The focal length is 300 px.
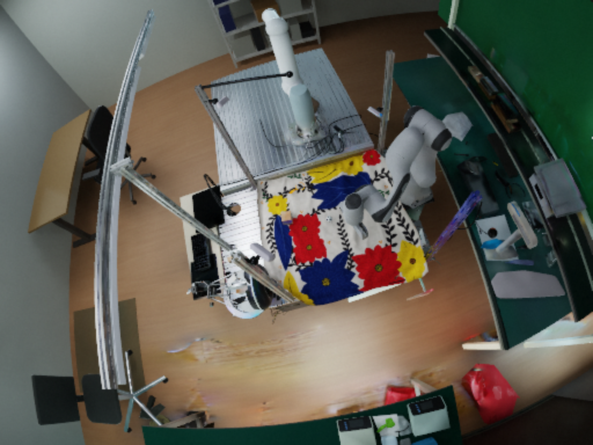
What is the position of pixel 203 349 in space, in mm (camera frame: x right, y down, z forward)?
(-798, 1086, 2302)

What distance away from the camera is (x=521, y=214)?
1138mm

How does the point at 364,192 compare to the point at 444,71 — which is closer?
the point at 364,192

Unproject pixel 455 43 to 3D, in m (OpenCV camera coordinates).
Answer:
(1.235, -1.387, 1.781)

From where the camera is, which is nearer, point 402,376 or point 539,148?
point 539,148

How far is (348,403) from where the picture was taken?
6.404 ft

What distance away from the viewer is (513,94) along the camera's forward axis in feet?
4.855

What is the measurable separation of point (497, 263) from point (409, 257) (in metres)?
0.565

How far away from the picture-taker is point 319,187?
1853 millimetres

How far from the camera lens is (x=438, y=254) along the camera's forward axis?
2278mm

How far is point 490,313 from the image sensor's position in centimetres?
199.7

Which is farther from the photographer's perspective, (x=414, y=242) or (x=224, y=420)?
(x=224, y=420)

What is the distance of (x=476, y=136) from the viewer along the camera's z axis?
181.2cm

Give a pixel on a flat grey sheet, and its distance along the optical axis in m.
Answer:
(511,287), 1.375 m

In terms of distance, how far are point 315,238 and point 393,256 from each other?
0.460m

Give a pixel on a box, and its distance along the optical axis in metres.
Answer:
(548,214), 1.174 metres

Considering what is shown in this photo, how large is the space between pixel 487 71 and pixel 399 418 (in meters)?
2.311

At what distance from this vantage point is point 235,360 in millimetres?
2224

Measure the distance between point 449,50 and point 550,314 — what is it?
6.434 ft
